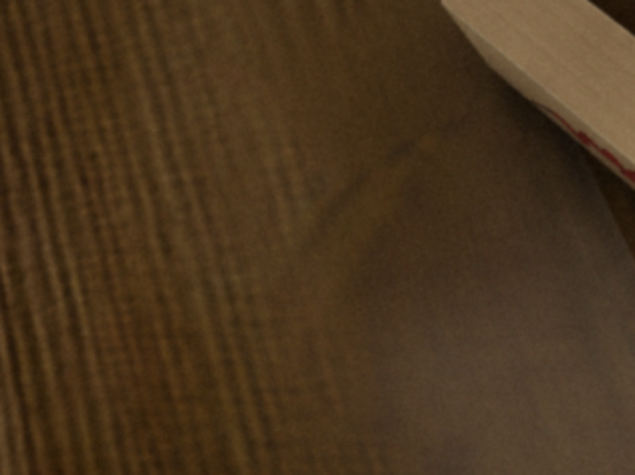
Q: is the surface at (545, 178) further away than 0.1m from cam
Yes or no?
A: Yes
Q: Along the viewing direction, how far away is the surface at (121, 174)? Measure in m.
A: 0.276m
Q: distance camera the surface at (150, 395)
Measure in m.
A: 0.259m
Q: How far is the surface at (410, 244) to the surface at (150, 395)? Measure in m.
A: 0.060m
Q: How far off is the surface at (410, 244) from whoever took this picture? Measure in m.
A: 0.245m
Q: How far does the camera sit from the surface at (273, 137)? Measure in m.
A: 0.263m
